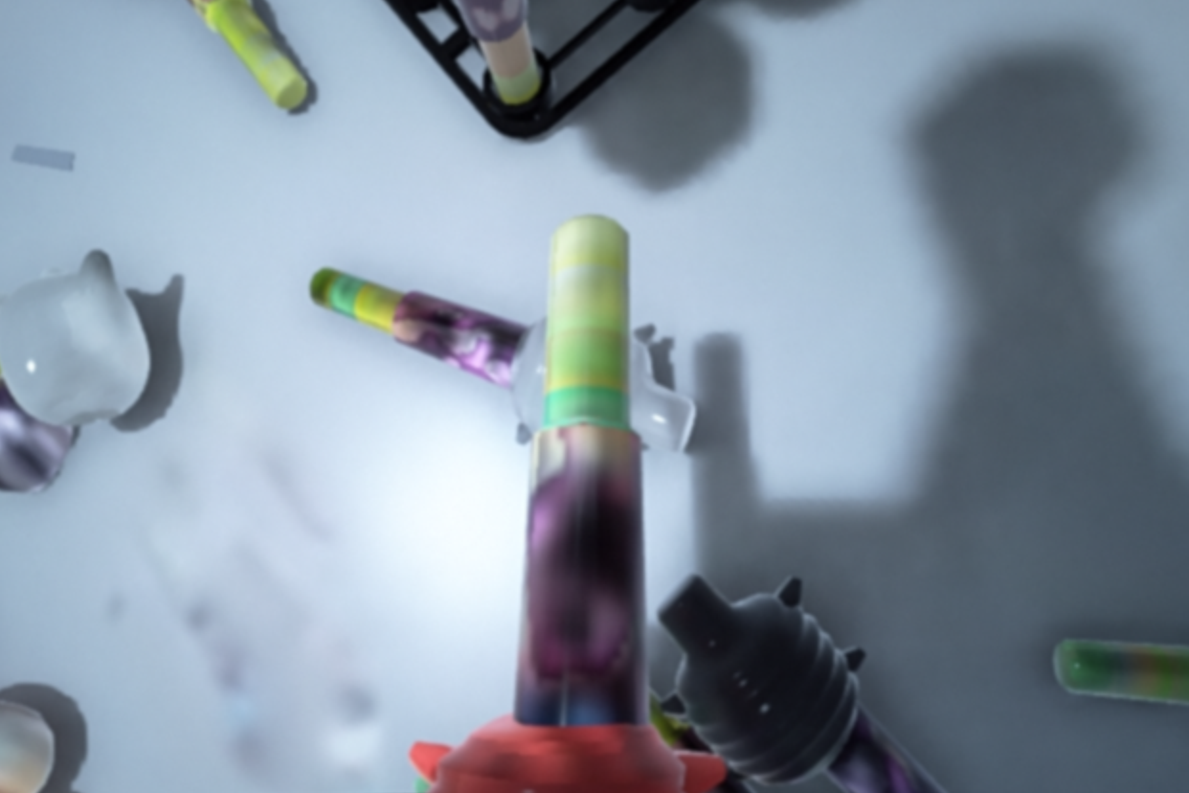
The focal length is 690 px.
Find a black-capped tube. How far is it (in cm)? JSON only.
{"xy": [741, 654], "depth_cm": 10.9}
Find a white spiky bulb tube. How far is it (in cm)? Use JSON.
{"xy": [437, 322], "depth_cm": 13.4}
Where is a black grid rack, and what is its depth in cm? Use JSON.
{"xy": [512, 125], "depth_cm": 14.6}
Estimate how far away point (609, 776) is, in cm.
5.5
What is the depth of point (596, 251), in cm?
7.3
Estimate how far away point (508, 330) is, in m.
0.130
